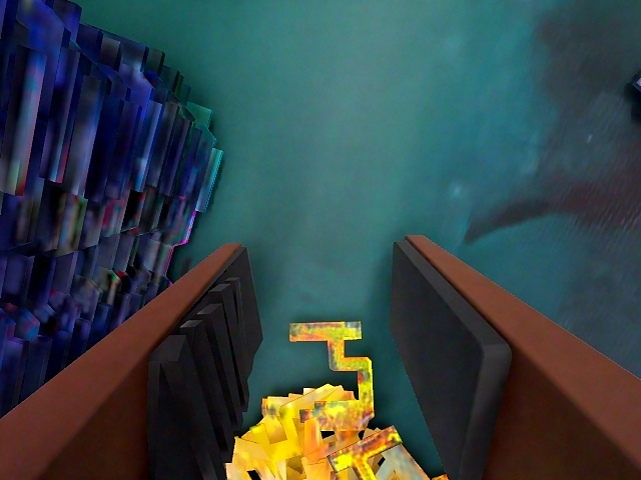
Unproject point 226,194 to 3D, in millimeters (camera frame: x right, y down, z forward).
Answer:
(-26, -13, 72)

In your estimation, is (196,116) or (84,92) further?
(196,116)

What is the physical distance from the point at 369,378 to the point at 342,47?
3.61 inches

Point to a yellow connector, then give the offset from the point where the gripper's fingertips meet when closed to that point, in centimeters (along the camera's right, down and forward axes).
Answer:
[361, 410], offset (1.1, 3.7, 0.9)

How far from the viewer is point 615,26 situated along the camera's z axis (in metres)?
0.065

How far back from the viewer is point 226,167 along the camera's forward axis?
71 mm

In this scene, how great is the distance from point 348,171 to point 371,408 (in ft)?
0.224

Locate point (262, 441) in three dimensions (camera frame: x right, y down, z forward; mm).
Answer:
(-17, 59, 75)

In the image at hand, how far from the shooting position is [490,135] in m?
0.069

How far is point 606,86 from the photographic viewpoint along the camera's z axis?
6.7 cm

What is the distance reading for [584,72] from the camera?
0.219ft

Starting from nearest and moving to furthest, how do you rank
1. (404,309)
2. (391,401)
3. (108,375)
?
1. (108,375)
2. (404,309)
3. (391,401)

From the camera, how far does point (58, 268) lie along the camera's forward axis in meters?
0.048

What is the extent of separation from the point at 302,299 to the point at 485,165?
6.4cm

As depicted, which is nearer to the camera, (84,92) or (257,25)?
(84,92)

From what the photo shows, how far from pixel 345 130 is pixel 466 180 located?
0.119ft

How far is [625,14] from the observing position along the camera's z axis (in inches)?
2.56

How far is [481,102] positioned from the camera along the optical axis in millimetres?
68
